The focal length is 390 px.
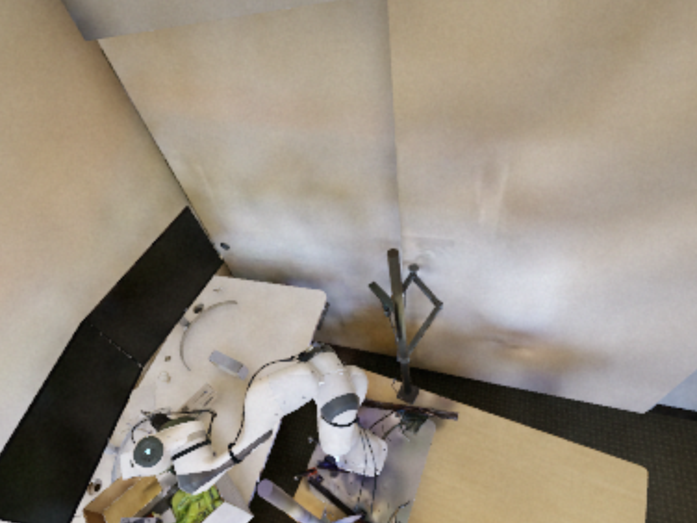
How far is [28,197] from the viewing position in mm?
1193

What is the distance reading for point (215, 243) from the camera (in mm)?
2193

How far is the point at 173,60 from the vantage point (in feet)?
4.574

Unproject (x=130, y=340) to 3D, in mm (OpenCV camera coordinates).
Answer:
(-875, 315, 1443)

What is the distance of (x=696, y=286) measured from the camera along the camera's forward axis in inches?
60.31

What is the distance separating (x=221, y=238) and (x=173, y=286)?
58.9 centimetres

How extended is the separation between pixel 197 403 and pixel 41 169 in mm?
1025

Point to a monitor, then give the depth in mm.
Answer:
(82, 412), 1217 mm

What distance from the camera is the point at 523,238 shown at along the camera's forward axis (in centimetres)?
155.6

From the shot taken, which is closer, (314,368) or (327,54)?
(314,368)

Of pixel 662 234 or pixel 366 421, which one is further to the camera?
pixel 366 421

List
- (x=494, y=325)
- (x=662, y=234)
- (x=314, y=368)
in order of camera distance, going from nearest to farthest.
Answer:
1. (x=314, y=368)
2. (x=662, y=234)
3. (x=494, y=325)

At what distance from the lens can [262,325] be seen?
5.980ft

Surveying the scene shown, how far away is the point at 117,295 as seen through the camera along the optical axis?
136.0 centimetres

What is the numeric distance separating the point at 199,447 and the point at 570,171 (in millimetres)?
1324

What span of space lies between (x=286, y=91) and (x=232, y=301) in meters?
1.019

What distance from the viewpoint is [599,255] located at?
1.530 m

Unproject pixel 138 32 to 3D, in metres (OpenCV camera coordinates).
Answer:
(-0.710, -0.760, 1.296)
